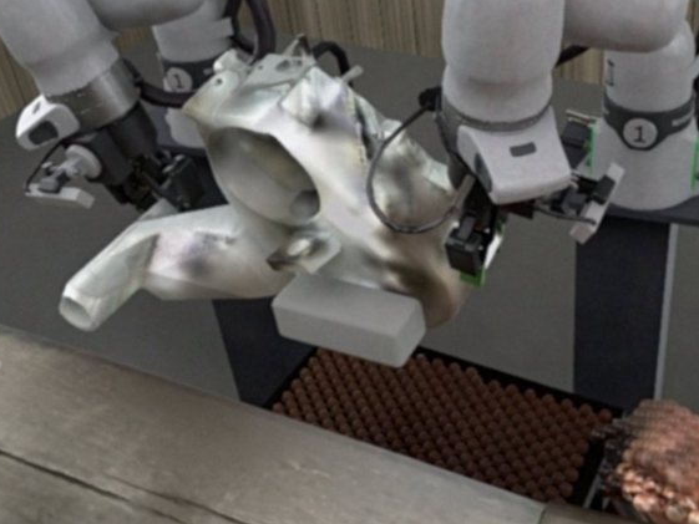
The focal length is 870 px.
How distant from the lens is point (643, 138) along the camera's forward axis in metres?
1.076

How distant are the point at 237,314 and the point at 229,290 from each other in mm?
702

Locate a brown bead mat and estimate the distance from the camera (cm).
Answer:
(373, 400), 134.5 cm

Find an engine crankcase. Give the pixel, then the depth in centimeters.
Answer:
(287, 172), 93.3 centimeters

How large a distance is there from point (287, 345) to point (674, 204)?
0.855m

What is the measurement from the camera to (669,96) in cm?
104.4

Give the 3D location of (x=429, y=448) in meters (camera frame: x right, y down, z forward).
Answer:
(0.115, 0.265, 1.258)

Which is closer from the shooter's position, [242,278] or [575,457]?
[242,278]

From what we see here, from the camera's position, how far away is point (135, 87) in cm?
96.7

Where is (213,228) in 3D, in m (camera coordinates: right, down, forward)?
(-0.148, -0.038, 0.989)

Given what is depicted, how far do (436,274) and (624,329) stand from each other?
0.600m

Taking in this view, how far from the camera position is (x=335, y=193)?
2.718 feet

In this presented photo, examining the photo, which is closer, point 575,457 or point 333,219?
point 333,219

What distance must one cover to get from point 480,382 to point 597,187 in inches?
27.27

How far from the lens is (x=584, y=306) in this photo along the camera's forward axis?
4.380ft

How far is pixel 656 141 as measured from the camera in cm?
107.7

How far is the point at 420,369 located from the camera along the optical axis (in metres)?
1.389

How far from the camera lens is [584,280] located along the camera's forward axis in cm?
130.4

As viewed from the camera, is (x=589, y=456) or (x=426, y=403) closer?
(x=589, y=456)
